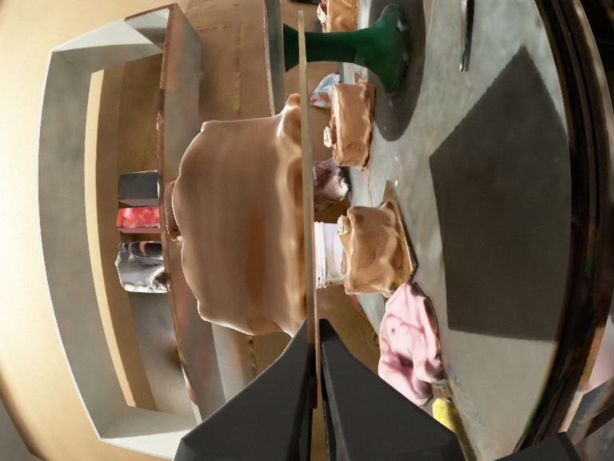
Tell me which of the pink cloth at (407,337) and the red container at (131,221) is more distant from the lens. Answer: The red container sits farther back.
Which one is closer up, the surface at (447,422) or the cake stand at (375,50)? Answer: Closer: the surface at (447,422)
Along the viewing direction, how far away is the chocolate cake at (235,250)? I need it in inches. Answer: Its depth is about 4.6in.
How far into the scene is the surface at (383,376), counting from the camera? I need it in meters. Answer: That's 0.314m.
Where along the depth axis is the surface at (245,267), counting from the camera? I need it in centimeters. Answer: It's about 11.8cm away.
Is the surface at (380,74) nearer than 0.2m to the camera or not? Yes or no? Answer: no
